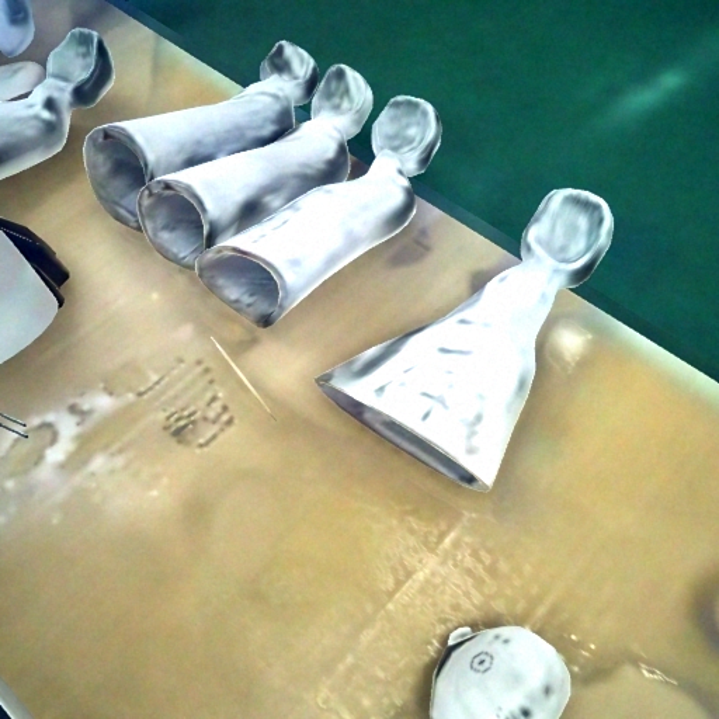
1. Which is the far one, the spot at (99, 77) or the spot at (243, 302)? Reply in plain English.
That would be the spot at (99, 77).
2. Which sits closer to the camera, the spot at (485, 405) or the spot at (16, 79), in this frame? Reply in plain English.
The spot at (485, 405), I think.
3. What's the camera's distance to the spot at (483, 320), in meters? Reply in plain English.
Looks like 0.365 m.
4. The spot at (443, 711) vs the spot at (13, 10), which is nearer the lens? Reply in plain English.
Pretty sure it's the spot at (443, 711).
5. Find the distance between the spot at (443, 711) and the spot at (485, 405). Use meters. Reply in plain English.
Approximately 0.127 m.
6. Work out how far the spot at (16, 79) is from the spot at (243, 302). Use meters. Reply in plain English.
It's about 0.264 m.
